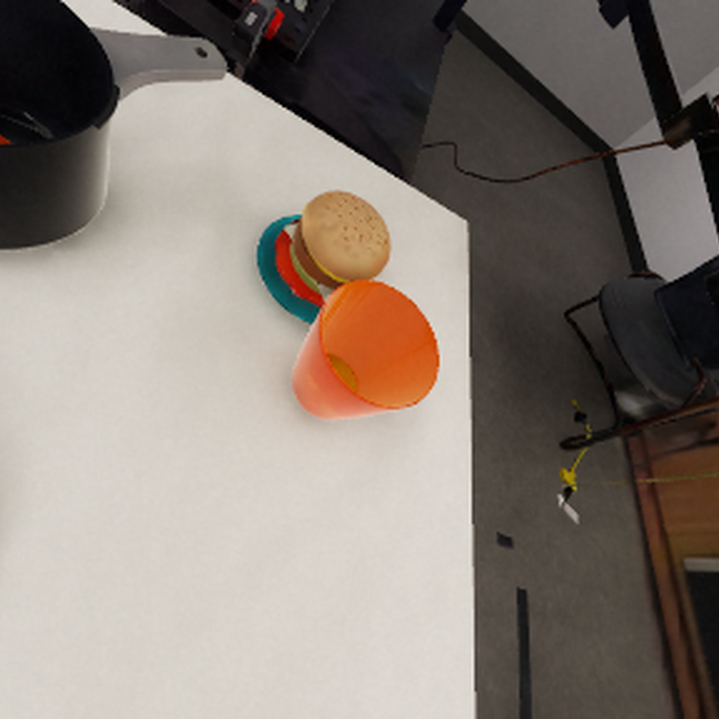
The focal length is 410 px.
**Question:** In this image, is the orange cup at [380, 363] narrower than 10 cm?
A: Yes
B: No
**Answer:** A

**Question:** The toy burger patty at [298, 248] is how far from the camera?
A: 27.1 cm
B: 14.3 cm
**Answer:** A

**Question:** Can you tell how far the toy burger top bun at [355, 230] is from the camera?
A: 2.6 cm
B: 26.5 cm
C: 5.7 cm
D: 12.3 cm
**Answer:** B

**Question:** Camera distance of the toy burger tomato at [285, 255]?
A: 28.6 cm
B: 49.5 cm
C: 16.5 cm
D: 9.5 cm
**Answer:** A

